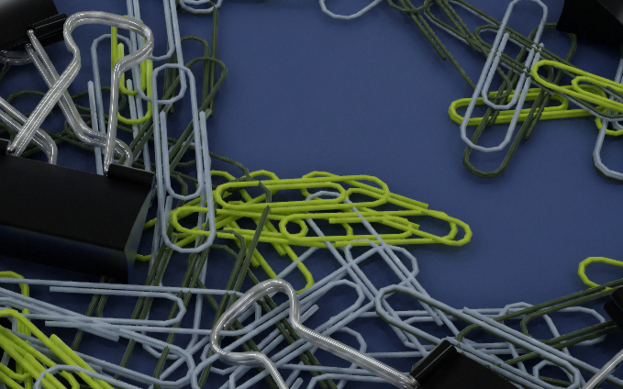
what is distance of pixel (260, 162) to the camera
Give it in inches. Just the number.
11.0

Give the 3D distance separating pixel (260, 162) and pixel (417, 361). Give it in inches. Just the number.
1.9

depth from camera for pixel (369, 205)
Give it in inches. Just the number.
10.6

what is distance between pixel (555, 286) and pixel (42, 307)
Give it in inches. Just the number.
3.3

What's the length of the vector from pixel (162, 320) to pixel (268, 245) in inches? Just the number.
0.9

